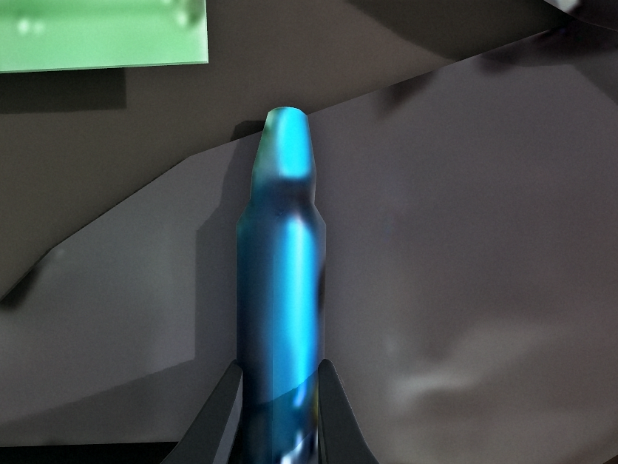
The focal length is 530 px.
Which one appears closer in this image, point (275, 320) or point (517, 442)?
point (275, 320)

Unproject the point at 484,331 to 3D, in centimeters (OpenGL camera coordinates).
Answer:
(4.6, -2.6, -13.8)

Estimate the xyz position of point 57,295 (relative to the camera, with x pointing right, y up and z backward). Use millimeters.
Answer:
(-65, -16, -138)

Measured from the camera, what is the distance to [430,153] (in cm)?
13.7

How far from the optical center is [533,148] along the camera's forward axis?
13.7cm

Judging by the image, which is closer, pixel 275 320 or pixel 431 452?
pixel 275 320

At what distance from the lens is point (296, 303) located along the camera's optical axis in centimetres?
11.9

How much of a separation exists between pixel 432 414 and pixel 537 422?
0.028m

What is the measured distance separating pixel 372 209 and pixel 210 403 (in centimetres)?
6.2

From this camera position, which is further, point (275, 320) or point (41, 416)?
point (41, 416)

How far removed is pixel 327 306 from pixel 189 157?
5.2 cm

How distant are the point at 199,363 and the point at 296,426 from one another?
0.108 feet

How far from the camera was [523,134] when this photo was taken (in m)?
0.137

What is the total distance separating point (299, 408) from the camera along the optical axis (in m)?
0.120

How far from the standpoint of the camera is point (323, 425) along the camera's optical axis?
10.2cm

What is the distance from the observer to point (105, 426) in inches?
5.46

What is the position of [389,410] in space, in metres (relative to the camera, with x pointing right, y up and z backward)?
(0.021, -0.046, -0.138)

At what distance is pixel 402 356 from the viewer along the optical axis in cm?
13.8

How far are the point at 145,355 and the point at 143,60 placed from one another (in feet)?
0.241

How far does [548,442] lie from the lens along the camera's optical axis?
138 mm

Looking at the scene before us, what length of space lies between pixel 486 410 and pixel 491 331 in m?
0.021
